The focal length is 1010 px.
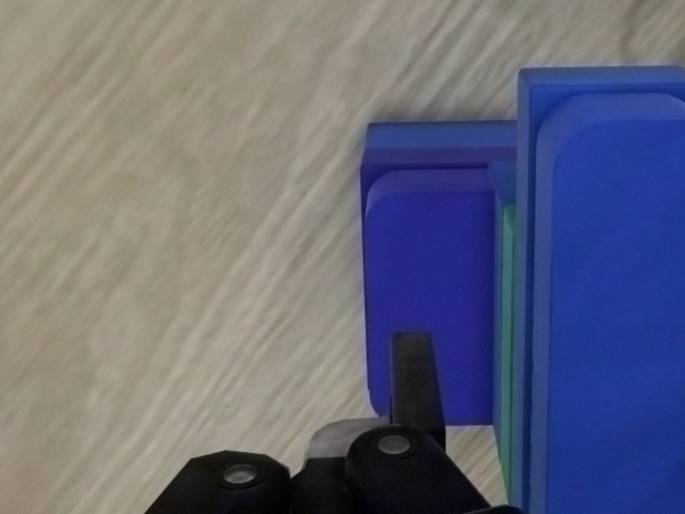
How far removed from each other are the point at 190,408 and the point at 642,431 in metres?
0.201

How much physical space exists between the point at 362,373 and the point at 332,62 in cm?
10.2

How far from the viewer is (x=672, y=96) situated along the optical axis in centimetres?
16.5

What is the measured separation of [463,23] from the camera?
0.291m

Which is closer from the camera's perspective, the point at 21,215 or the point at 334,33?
the point at 334,33

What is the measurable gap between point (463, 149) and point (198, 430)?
0.140 m

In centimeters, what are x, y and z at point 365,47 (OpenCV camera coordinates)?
(0.7, -6.2, 29.5)

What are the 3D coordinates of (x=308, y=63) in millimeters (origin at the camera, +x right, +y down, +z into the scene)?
(-10, -58, 297)

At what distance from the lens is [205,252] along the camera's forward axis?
319mm

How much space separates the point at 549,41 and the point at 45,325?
0.182m

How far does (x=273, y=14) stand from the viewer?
29.3cm

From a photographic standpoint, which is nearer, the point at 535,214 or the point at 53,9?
the point at 535,214

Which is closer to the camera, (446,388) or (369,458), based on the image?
(369,458)

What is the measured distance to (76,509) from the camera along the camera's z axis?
1.158ft

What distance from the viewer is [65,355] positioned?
334mm

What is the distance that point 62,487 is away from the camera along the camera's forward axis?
1.150 feet

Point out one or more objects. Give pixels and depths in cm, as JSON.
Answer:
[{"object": "long blue block", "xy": [607, 135], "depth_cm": 14.8}]

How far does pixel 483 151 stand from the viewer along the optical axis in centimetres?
26.0
